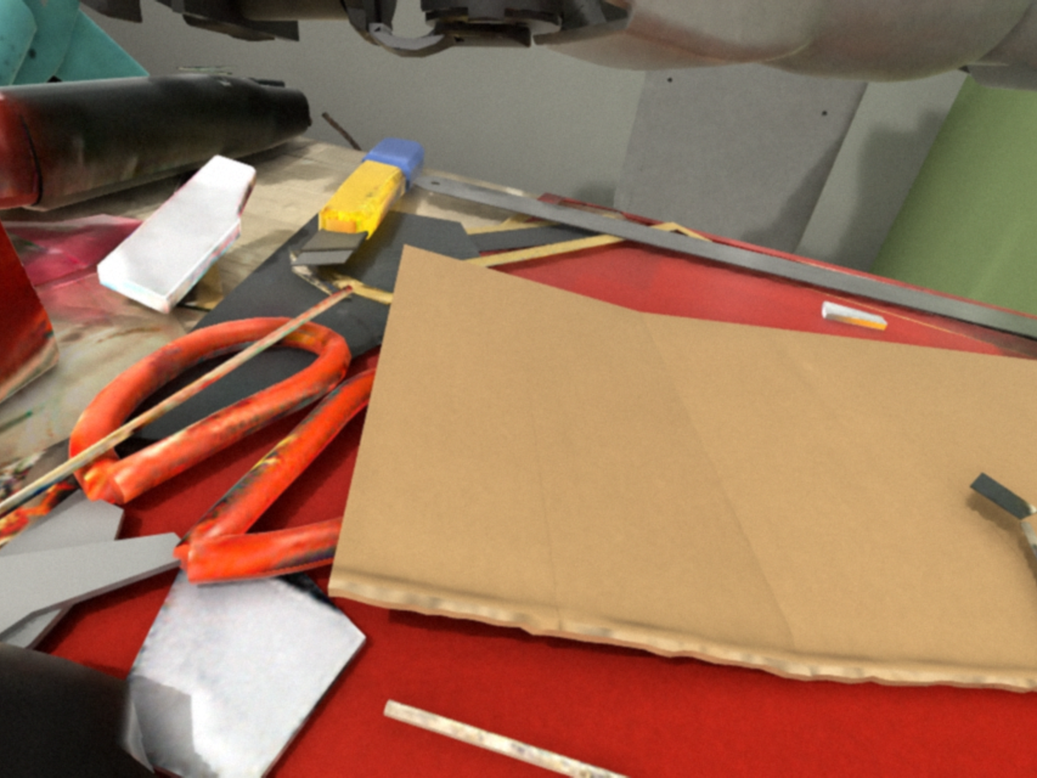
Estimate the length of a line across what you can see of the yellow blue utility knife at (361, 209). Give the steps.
Actual size ≈ 2.4 cm
Opposite edges: (338, 190), (379, 224)
Apparent size = √((379 - 338)² + (224 - 190)²) = 53 px
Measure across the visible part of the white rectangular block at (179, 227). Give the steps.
Actual size ≈ 3.1 cm
Opposite edges: (159, 207), (215, 263)
Apparent size = √((215 - 159)² + (263 - 207)²) = 79 px
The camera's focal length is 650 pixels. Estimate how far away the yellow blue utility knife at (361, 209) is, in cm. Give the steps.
Distance = focal length · actual size / apparent size = 650 · 2.4 / 53 = 29.4 cm
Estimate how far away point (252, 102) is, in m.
0.366
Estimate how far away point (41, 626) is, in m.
0.121
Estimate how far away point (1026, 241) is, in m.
1.201
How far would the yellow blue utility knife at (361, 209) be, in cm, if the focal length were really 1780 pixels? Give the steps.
Distance = focal length · actual size / apparent size = 1780 · 2.4 / 53 = 80.6 cm
